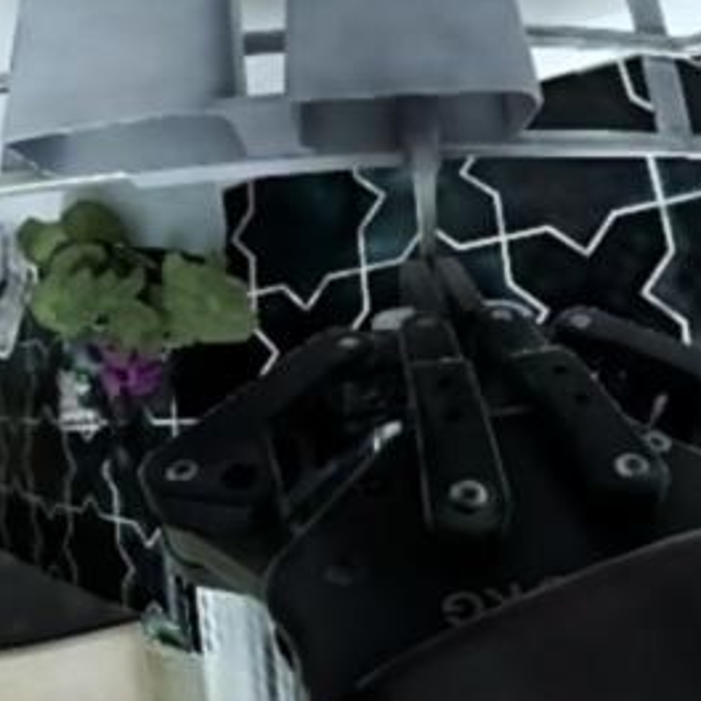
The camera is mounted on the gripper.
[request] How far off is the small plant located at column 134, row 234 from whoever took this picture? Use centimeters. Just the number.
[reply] 32.0
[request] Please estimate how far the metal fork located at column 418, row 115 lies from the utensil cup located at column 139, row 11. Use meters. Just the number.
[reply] 0.087
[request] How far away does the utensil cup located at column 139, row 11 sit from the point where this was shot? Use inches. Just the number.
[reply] 5.0
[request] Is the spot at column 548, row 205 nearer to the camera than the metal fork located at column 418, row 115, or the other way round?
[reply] metal fork located at column 418, row 115
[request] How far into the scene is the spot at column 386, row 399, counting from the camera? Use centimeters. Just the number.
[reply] 12.4
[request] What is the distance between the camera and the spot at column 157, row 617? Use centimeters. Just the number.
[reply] 51.1
